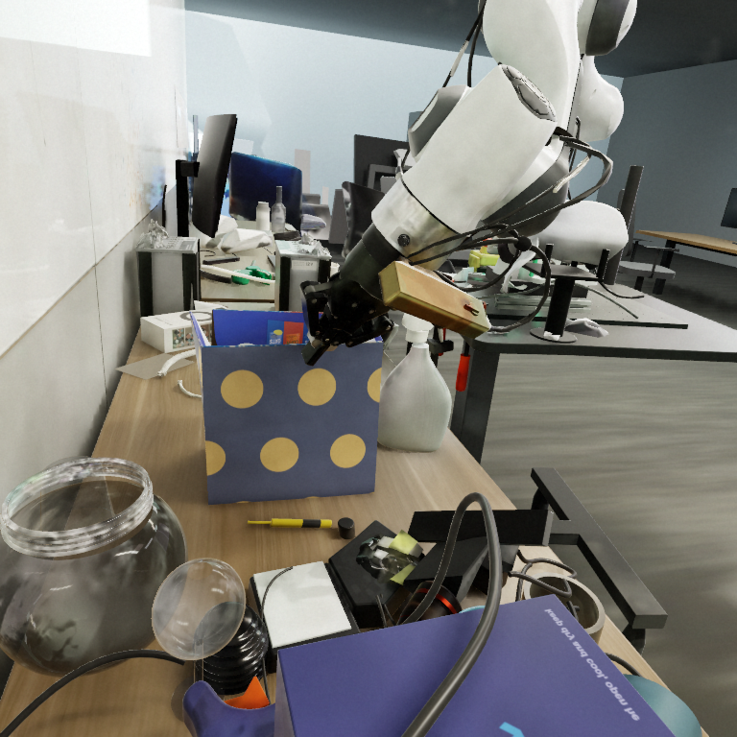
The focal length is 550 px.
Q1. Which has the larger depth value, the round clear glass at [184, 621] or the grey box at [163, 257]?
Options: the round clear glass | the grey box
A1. the grey box

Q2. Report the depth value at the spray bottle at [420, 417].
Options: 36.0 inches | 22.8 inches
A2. 36.0 inches

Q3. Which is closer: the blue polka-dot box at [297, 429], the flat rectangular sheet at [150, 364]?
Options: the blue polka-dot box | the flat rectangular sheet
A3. the blue polka-dot box

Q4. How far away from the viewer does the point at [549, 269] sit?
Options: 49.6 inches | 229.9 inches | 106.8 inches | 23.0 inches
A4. 23.0 inches

